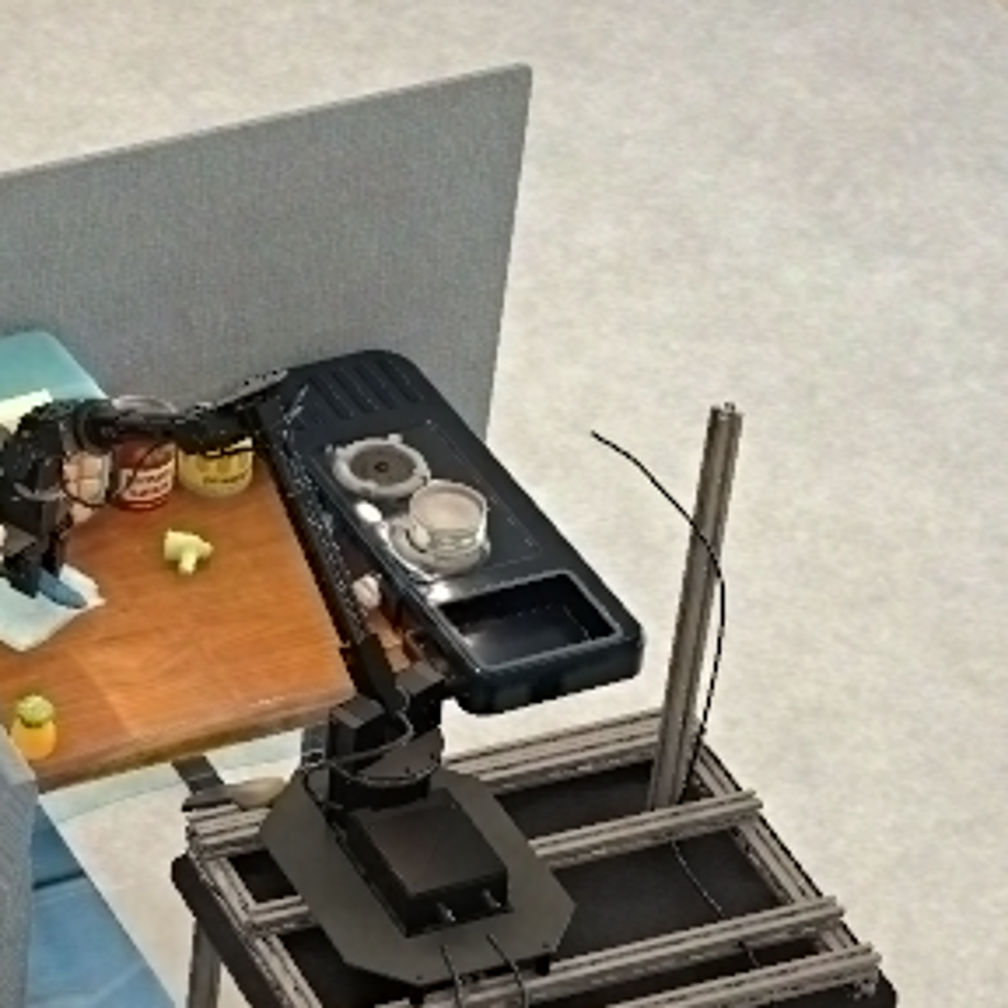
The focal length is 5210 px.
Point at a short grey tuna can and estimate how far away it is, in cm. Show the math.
Pixel: (446, 512)
Edge pixels: (410, 518), (486, 518)
Apparent size = 486 - 410 = 76 px
Real size ≈ 6.9 cm
Distance from the camera = focal length × real size / apparent size = 5210 × 6.9 / 76 = 473.0 cm
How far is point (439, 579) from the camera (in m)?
4.51
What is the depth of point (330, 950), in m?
4.20
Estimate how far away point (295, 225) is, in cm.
466.8
